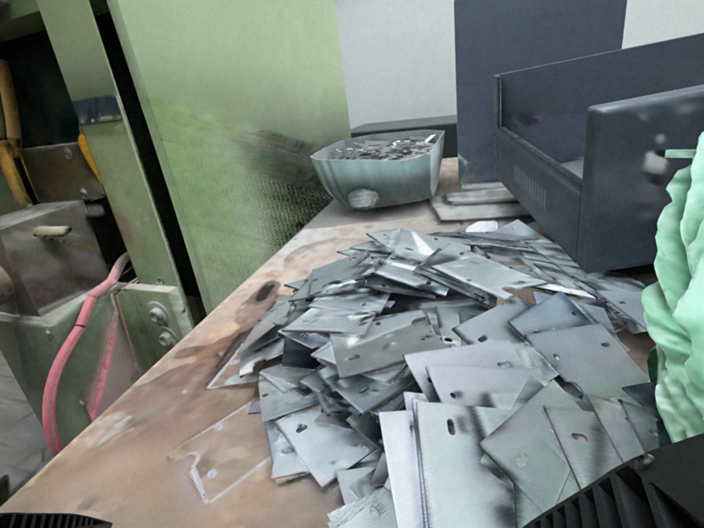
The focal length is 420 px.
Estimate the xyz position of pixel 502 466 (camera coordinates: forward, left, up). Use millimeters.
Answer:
(175, -63, -85)

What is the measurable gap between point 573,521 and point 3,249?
0.60m

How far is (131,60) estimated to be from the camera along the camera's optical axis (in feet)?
1.54

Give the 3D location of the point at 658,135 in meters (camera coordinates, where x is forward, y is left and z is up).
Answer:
(0.325, -0.238, 0.100)

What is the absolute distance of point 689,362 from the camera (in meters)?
0.12

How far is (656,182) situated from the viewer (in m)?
0.34

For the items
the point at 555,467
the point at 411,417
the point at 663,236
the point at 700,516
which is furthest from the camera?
the point at 411,417

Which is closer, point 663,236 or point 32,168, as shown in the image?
point 663,236

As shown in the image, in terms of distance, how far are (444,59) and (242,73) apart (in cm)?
119.3

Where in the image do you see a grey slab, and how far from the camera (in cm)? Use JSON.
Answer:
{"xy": [499, 214], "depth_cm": 62.8}

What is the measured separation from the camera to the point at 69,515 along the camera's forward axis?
0.19m

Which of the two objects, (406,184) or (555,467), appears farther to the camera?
(406,184)

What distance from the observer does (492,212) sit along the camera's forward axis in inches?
25.37

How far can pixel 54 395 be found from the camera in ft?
1.59

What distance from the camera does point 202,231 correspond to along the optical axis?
22.54 inches

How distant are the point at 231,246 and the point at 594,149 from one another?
1.581 feet

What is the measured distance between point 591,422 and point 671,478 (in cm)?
15.1

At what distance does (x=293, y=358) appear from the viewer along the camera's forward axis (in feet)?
1.00

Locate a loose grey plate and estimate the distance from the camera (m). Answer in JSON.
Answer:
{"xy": [541, 318], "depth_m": 0.278}
